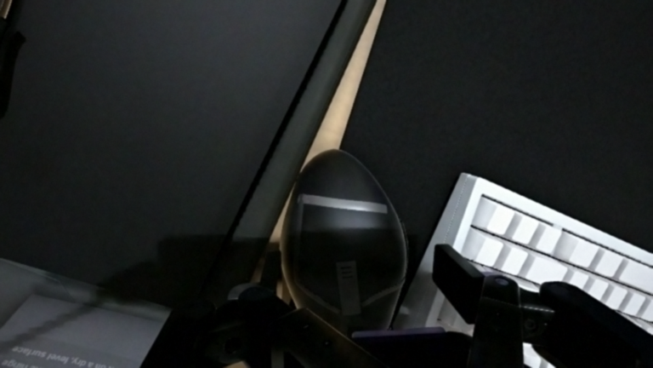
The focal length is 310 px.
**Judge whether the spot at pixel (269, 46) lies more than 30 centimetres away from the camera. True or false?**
false

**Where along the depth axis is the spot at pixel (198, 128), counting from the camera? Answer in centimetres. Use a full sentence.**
In this image, the depth of the spot at pixel (198, 128) is roughly 13.5 centimetres.

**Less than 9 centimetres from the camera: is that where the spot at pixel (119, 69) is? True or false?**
false

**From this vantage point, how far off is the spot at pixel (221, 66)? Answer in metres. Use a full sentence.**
The spot at pixel (221, 66) has a depth from the camera of 0.132 metres.

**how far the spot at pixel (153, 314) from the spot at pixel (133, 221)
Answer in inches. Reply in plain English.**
Straight-line distance, the spot at pixel (153, 314) to the spot at pixel (133, 221): 2.3 inches.

